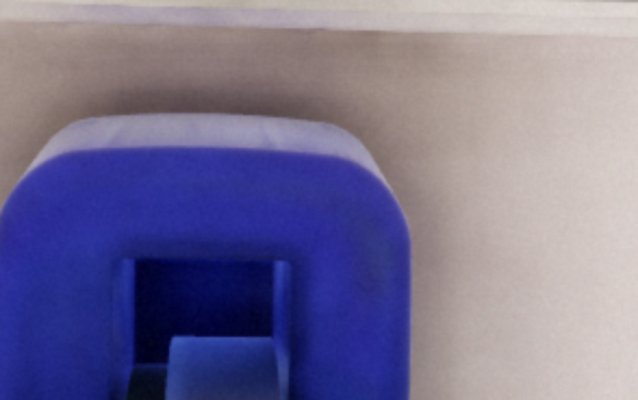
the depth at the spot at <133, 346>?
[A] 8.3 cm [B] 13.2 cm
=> B
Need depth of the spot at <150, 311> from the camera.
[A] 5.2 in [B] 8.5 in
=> A
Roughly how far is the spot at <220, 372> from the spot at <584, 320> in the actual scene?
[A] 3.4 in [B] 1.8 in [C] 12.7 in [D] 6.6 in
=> A
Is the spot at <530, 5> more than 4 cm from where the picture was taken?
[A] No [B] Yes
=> B
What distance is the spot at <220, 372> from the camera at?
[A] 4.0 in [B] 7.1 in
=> A
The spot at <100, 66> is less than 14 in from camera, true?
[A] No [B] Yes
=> B
